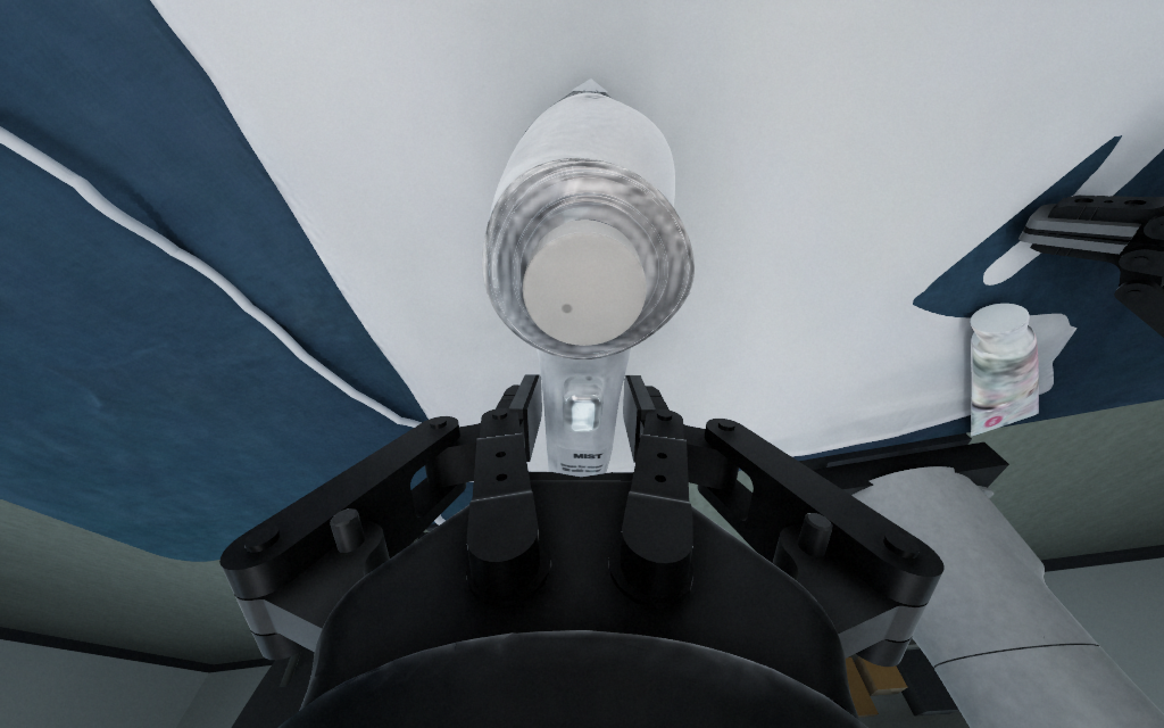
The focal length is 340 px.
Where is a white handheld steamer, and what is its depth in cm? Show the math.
Location: (575, 270)
Edges: (489, 299), (693, 255)
Size in pixels = √((693 - 489)² + (299 - 255)²) = 209 px
True size ≈ 5.2 cm
Depth = focal length · true size / size in pixels = 340 · 5.2 / 209 = 8.5 cm
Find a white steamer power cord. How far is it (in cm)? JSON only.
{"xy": [147, 233], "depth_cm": 19.0}
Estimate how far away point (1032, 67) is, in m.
0.16
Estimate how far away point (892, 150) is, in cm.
18.3
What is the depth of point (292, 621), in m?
0.06
